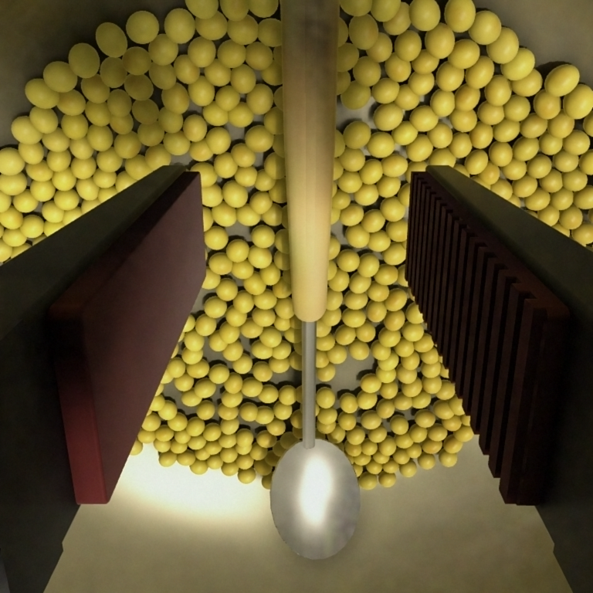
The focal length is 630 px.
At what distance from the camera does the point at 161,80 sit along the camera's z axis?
0.500 ft

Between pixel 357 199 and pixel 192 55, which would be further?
pixel 357 199

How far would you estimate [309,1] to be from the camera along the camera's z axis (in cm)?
12.5

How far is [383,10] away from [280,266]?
7.7cm

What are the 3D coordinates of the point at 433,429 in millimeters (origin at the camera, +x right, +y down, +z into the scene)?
(51, 49, 235)

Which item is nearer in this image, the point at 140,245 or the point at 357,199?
the point at 140,245

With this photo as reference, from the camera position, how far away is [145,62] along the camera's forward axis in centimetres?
14.9

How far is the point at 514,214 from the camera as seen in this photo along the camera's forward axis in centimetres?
8.3

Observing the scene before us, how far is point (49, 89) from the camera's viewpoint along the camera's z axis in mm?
150

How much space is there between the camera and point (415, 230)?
0.11 meters

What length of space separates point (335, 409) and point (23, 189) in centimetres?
12.8

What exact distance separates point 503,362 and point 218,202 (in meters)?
0.12

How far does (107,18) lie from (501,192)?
10.8 centimetres

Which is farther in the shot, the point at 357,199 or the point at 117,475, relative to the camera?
the point at 357,199

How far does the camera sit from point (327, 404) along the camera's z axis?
225 mm

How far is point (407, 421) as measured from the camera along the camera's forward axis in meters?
0.24

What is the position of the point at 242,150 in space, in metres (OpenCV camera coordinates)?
(-0.014, -0.038, 0.166)
